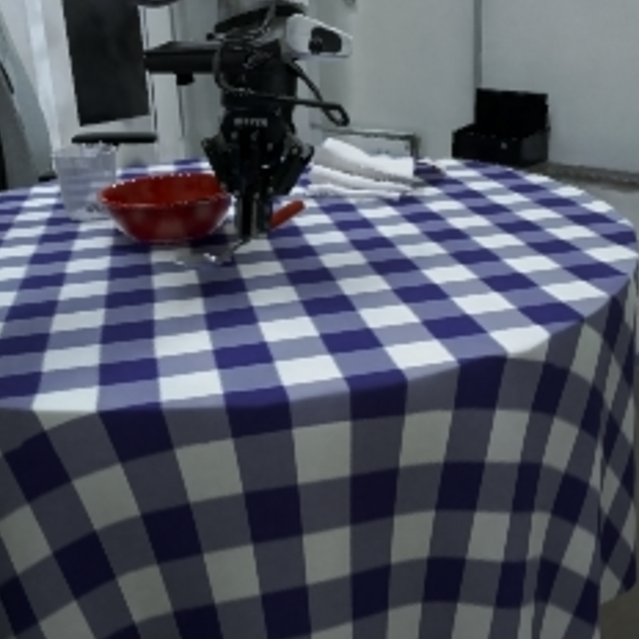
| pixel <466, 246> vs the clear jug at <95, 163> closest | pixel <466, 246> |
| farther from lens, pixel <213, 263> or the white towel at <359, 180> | the white towel at <359, 180> |
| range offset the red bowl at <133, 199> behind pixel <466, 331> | 33.3 cm |
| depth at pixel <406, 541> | 63.6 cm |
